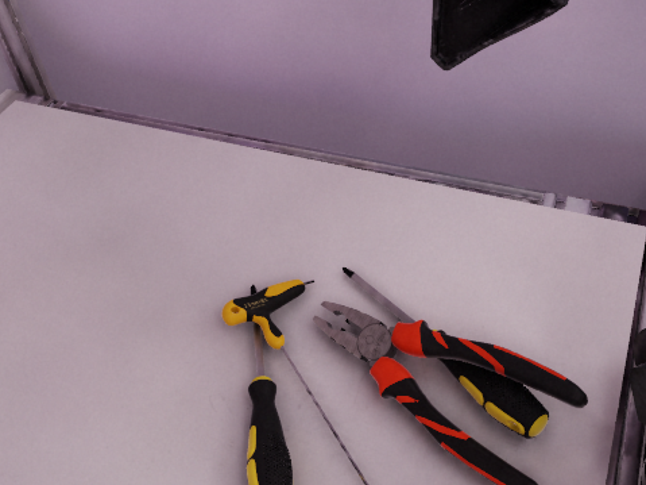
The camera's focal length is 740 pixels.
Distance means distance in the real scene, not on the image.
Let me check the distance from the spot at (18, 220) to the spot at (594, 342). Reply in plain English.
approx 53.5 centimetres
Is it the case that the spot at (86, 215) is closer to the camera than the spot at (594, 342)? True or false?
False
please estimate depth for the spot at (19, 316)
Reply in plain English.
It's about 63.2 centimetres away.
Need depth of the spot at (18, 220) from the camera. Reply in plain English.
Roughly 71.8 centimetres from the viewpoint.
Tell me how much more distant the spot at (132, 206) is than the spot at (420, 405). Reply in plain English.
Close to 19.8 centimetres.
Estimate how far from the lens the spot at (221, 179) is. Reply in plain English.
Approximately 73.2 centimetres.
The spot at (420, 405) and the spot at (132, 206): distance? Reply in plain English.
About 35.4 centimetres apart.
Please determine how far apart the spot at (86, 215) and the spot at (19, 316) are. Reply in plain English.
~12.7 centimetres
